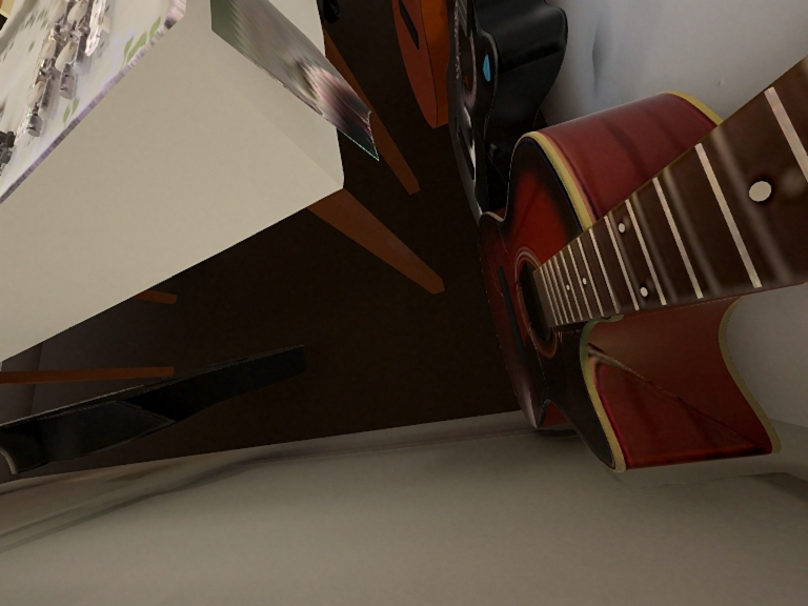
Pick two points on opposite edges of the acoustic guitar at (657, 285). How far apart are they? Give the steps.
Real size ~ 27.2 cm
Edges: (637, 99), (678, 464)
Size in the image = sqrt((678 - 637)**2 + (464 - 99)**2) = 367 px
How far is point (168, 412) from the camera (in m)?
0.508
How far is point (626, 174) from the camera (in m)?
0.183
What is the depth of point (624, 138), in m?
0.194
